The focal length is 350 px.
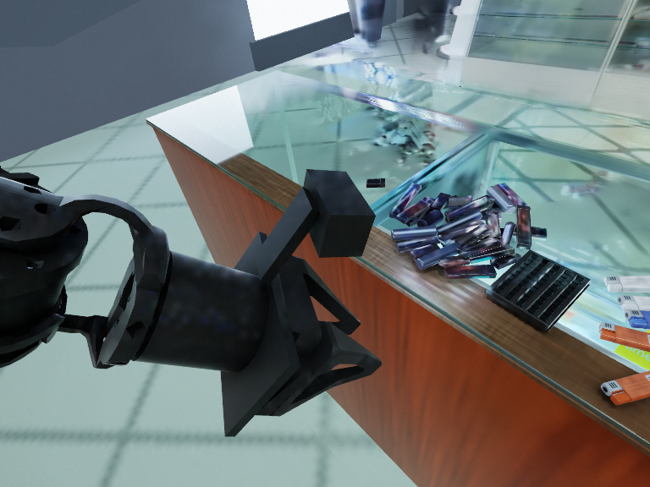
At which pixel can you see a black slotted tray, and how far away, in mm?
(549,285), 532 mm

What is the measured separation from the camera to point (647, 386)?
1.345 ft

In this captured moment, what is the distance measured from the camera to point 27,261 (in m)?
0.13

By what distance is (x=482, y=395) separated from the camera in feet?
1.93

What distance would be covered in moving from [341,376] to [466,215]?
0.50m

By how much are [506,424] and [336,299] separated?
0.51 metres

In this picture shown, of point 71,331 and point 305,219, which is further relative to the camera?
point 71,331

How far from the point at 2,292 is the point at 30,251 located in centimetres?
1.7

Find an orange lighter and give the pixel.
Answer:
[625, 339]

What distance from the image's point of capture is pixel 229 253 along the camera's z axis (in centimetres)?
144.2

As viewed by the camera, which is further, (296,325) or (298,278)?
(298,278)

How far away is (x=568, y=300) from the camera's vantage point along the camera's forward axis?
19.92 inches

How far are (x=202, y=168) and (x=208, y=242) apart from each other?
0.61m

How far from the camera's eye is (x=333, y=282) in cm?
81.3

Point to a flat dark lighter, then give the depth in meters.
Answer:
[472,238], 0.602 meters

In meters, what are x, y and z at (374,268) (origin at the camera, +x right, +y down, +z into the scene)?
(0.087, 0.044, 0.618)

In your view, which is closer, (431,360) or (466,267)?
(466,267)

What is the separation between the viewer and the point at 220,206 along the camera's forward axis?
1.19m

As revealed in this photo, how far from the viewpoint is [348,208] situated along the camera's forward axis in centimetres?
15.6

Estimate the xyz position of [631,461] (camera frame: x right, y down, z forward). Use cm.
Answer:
(37.0, 26.3, 42.3)
